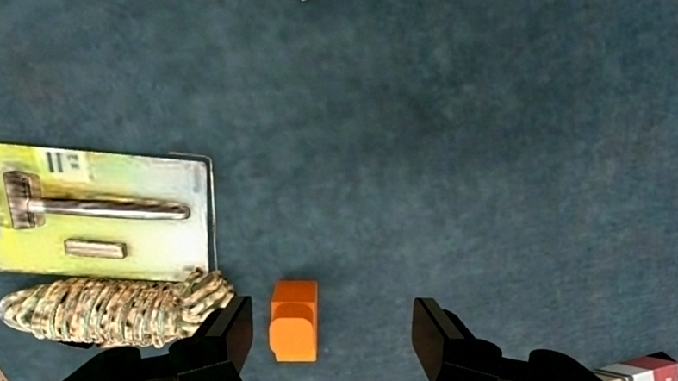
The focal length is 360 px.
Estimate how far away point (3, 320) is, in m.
0.266
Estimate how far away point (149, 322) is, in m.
0.250
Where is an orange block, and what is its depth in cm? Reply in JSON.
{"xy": [295, 330], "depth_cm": 23.3}
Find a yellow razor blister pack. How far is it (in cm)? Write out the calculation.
Pixel: (127, 225)
Edge pixels: (63, 274), (70, 150)
Apparent size = sqrt((70 - 63)**2 + (274 - 150)**2) = 124 px
True size ~ 9.5 cm
Depth = focal length * true size / apparent size = 360 * 9.5 / 124 = 27.6 cm
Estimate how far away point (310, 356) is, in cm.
27.8
